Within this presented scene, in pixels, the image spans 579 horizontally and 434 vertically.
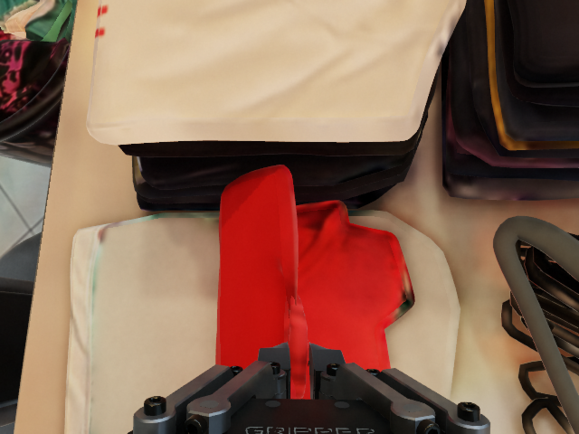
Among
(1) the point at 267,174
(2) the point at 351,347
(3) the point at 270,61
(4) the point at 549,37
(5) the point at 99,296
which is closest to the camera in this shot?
(4) the point at 549,37

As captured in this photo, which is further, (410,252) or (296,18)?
(410,252)

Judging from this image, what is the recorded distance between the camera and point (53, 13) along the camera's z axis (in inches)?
28.74

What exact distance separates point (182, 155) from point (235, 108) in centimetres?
6.1

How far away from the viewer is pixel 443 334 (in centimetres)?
31.5

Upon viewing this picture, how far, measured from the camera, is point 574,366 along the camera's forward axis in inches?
11.06

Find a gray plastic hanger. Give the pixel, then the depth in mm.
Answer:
(563, 384), 246 mm

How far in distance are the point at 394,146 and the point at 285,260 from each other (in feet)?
0.272

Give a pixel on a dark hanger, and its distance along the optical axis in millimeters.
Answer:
[532, 407], 297 millimeters

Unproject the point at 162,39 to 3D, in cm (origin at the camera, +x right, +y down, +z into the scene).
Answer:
(-6.7, -9.4, 24.4)

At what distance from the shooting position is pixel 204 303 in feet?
1.154

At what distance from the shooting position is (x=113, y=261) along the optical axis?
373mm

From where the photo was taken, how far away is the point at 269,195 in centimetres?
24.6

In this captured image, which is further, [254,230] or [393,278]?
[393,278]

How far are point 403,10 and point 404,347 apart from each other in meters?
0.213

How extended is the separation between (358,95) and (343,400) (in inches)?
5.47

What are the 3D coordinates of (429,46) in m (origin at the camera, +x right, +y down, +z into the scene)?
(0.065, -0.080, 0.216)

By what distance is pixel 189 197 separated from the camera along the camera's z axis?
341mm

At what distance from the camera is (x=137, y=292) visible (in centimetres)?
36.4
